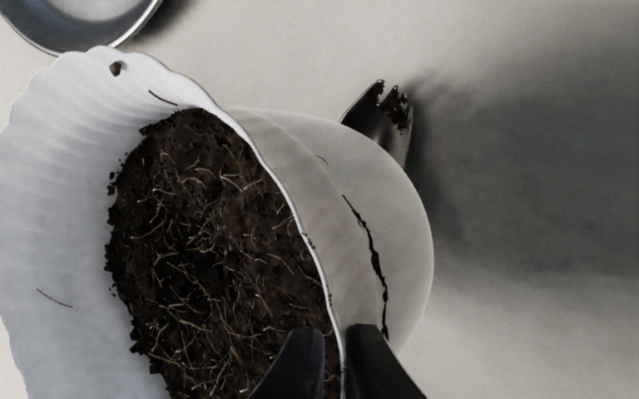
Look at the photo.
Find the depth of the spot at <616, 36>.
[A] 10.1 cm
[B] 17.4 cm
[B] 17.4 cm
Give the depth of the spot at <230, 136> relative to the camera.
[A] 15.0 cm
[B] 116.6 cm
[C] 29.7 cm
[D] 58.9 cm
[A] 15.0 cm
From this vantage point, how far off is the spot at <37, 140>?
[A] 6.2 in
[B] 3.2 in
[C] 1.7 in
[A] 6.2 in
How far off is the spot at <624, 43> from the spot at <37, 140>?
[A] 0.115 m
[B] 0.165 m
[B] 0.165 m
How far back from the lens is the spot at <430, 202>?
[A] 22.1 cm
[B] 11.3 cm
[A] 22.1 cm
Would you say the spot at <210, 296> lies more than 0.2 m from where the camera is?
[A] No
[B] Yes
[A] No
